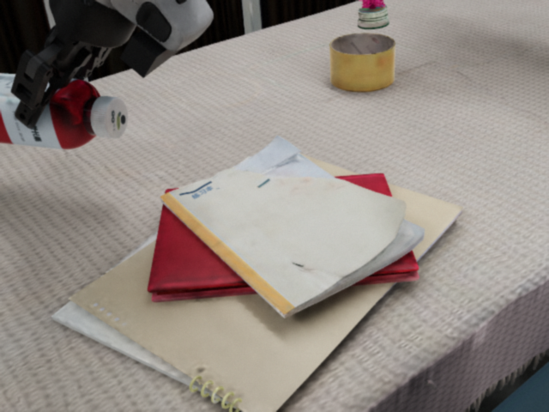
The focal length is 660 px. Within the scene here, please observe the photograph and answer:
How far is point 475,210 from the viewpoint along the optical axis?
0.637 m

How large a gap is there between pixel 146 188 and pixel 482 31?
25.40 inches

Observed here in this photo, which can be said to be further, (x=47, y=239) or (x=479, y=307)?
(x=47, y=239)

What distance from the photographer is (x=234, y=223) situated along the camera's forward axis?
0.584 meters

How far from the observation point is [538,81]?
883 millimetres

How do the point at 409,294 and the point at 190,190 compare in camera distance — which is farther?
the point at 190,190

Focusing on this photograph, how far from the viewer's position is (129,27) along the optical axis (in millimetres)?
564

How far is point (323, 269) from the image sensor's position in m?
0.520

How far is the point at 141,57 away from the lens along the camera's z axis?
0.531m

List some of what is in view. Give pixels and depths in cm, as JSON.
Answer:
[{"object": "red book", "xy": [175, 261], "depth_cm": 55.7}, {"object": "feathered shuttlecock", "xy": [372, 21], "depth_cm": 85.5}, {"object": "white notebook", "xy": [320, 216], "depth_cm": 58.0}, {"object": "yellow tape roll", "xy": [365, 63], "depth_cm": 86.4}]

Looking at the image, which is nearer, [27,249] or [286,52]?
[27,249]

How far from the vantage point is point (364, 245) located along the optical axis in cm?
53.4

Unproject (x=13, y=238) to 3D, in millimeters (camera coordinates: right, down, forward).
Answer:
(-260, 32, 653)

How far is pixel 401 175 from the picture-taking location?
27.64 inches

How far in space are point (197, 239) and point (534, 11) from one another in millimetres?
839

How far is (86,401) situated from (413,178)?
1.309 ft

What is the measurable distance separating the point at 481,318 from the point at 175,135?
45.4cm

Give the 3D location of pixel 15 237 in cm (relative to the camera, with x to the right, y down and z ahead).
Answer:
(-25.7, 3.1, 65.4)
